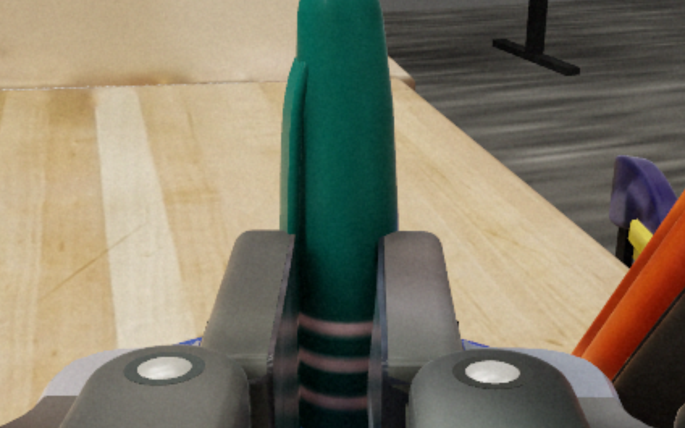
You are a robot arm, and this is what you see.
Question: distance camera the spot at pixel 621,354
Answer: 134 millimeters.

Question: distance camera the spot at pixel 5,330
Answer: 379 millimeters.

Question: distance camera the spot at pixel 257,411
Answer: 89 millimeters.

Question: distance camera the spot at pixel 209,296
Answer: 409 millimeters.

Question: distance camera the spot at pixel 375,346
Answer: 101 millimeters.

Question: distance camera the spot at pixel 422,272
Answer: 108 millimeters.

